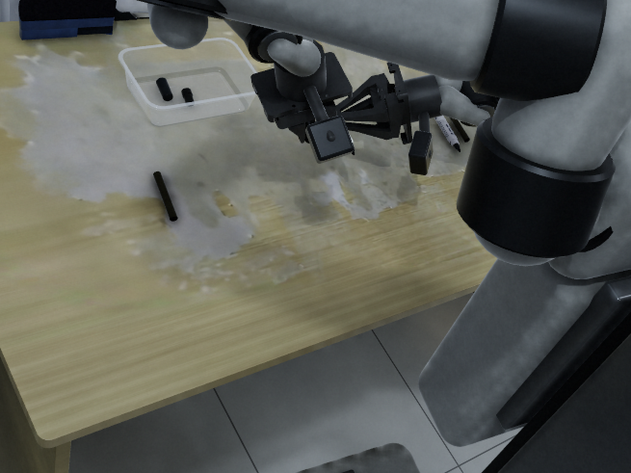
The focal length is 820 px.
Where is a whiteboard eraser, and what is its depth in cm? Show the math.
Location: (55, 18)
Opposite edges: (18, 15), (115, 10)
Size in pixels = sqrt((115 - 18)**2 + (15 - 10)**2) = 97 px
Actual size ~ 12.4 cm
Distance from the camera = focal length * actual size / size in pixels = 820 * 12.4 / 97 = 104.8 cm
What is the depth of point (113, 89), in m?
1.097
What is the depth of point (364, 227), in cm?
110.0
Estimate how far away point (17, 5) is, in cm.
110.1
